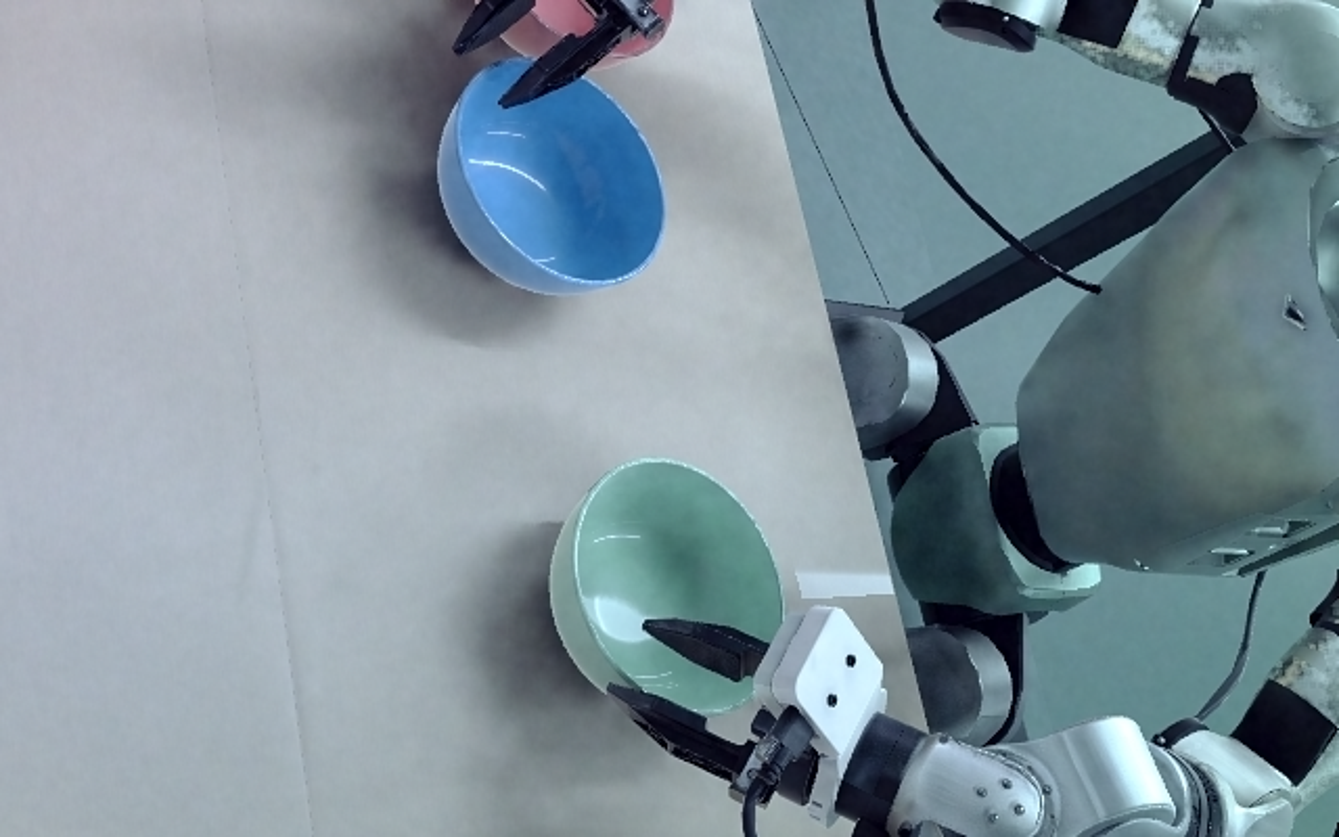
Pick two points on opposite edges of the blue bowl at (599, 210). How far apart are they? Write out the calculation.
Actual size ≈ 13.1 cm
Opposite edges: (460, 94), (640, 273)
Size in pixels = √((640 - 460)² + (273 - 94)²) = 254 px
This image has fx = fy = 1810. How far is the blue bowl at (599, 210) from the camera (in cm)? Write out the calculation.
Distance = focal length × actual size / size in pixels = 1810 × 13.1 / 254 = 93.4 cm
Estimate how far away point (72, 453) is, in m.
0.783
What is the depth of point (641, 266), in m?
0.955
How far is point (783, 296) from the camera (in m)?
1.106
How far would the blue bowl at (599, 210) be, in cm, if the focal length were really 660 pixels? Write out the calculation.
Distance = focal length × actual size / size in pixels = 660 × 13.1 / 254 = 34.0 cm
